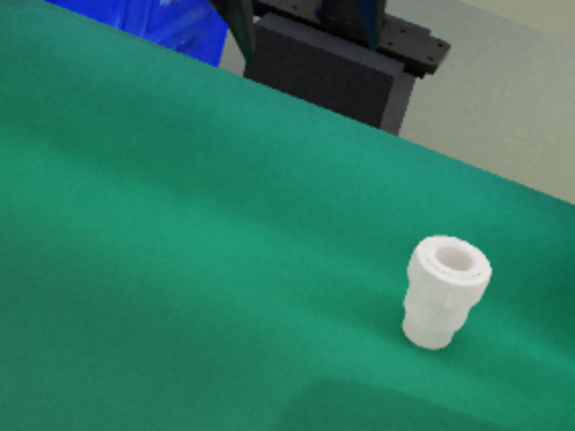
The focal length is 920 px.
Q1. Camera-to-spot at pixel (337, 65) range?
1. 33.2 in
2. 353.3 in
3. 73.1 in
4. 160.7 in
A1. 1

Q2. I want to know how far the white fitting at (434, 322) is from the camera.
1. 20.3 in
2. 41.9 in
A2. 1

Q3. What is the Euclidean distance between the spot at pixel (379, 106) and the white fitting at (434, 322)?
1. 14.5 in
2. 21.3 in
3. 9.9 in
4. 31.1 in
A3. 1

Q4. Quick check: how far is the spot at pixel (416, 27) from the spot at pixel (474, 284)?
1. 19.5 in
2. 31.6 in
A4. 1

